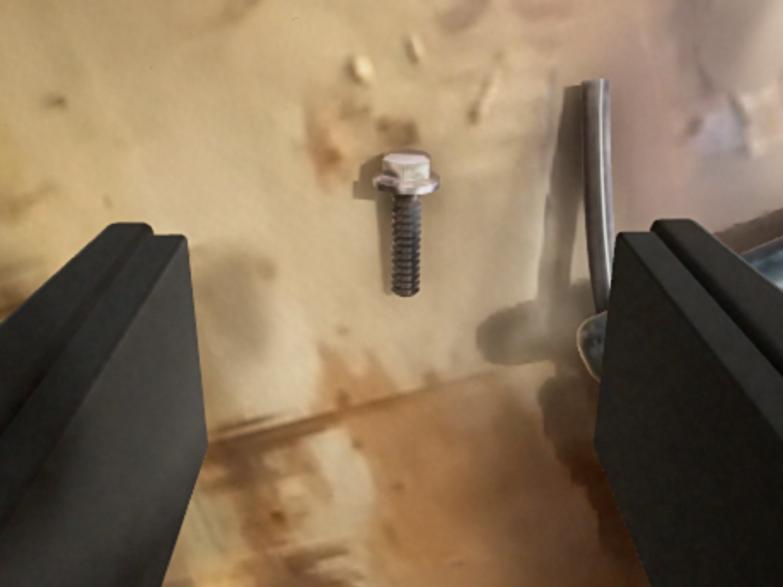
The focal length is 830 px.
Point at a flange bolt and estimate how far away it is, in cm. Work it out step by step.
Location: (394, 176)
Endpoints: (406, 148), (406, 296)
Apparent span = 296 - 148 = 148 px
True span ~ 2.9 cm
Distance from the camera = focal length * true span / apparent span = 830 * 2.9 / 148 = 16.3 cm
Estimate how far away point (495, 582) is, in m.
0.180
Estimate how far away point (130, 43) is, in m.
0.160
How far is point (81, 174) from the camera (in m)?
0.169
